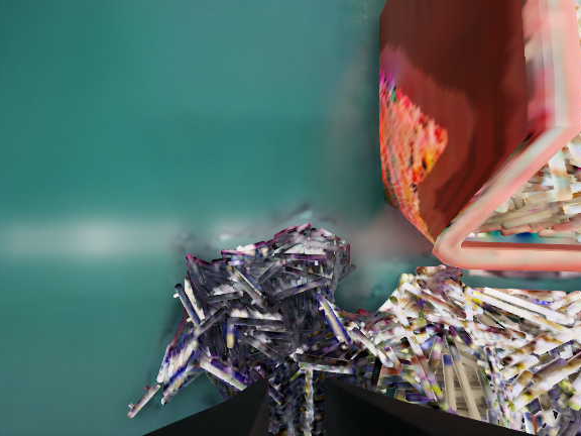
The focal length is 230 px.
### Tell me the distance from the camera to the thin strip at (x=310, y=387). In mm, please. Format: JSON
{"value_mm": 80}

### Depth estimate for the spot at (x=535, y=422), please. In mm, please. Format: JSON
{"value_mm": 85}

### What distance is the spot at (x=370, y=153) from the camera at? In mm, please. Format: JSON
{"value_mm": 102}

### Determine whether the spot at (x=233, y=123) is located at a distance greater than 70 millimeters from the camera. Format: JSON
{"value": true}

### What's the z-distance of the spot at (x=164, y=150) from the camera? In mm, please. Format: JSON
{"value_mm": 95}

### What's the depth to the spot at (x=305, y=201)? In mm, please. Format: JSON
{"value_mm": 97}

### Is the spot at (x=288, y=124) less than 45 millimeters from the camera? Format: JSON
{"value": false}

### Can you tell how far the spot at (x=576, y=370) is from the camera? In mm, please. Format: JSON
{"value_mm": 91}

